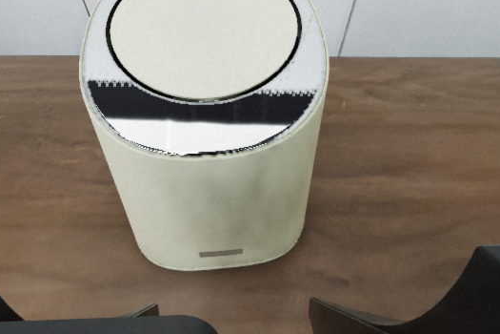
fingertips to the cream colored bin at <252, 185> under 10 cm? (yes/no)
Yes

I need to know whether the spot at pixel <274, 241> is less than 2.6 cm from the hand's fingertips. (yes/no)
No

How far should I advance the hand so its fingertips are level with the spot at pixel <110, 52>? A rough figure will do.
4 cm

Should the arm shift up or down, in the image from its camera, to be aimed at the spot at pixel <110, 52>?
Up

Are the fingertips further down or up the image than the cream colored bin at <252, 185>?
Down

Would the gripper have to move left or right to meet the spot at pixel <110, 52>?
Left

